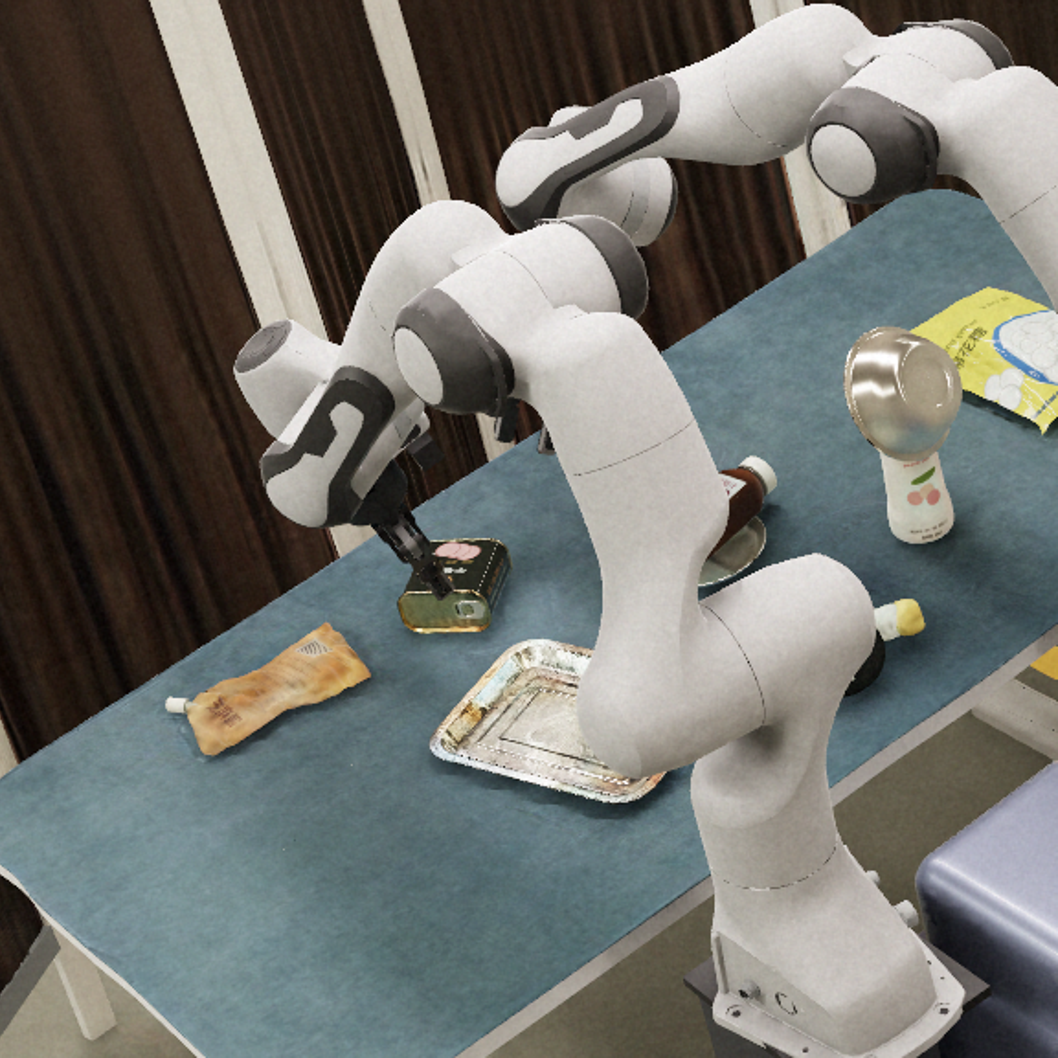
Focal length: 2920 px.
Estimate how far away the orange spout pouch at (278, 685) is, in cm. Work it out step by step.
Real span ≈ 18.3 cm
Opposite edges: (195, 730), (350, 648)
Apparent span = √((350 − 195)² + (730 − 648)²) = 175 px
Distance from the camera = focal length × real span / apparent span = 2920 × 18.3 / 175 = 305.3 cm
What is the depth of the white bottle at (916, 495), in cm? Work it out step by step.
Real span ≈ 6.0 cm
Opposite edges: (887, 499), (947, 492)
Apparent span = √((947 − 887)² + (499 − 492)²) = 60 px
Distance from the camera = focal length × real span / apparent span = 2920 × 6.0 / 60 = 292.0 cm
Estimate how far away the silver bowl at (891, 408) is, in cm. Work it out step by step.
Real span ≈ 11.5 cm
Opposite edges: (876, 448), (922, 338)
Apparent span = √((922 − 876)² + (448 − 338)²) = 119 px
Distance from the camera = focal length × real span / apparent span = 2920 × 11.5 / 119 = 282.2 cm
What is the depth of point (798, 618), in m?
2.28
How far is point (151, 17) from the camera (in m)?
3.04
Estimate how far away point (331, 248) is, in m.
3.33
